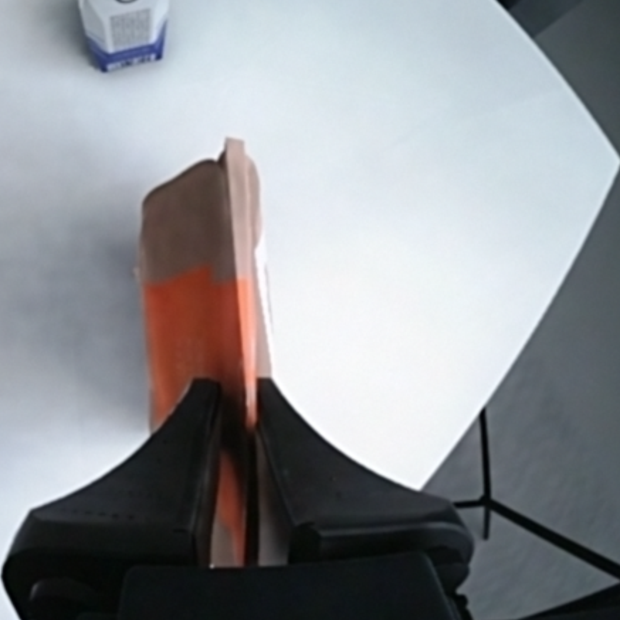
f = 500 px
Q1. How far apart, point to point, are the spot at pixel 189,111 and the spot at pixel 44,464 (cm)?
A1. 24.5

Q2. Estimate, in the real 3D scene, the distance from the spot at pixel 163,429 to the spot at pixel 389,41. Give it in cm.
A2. 34.9

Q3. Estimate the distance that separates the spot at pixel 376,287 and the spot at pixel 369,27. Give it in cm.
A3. 19.7

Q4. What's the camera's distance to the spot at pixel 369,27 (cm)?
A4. 33.4

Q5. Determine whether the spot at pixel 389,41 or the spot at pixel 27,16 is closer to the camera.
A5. spot at pixel 27,16

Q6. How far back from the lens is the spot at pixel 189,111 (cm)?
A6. 29.4

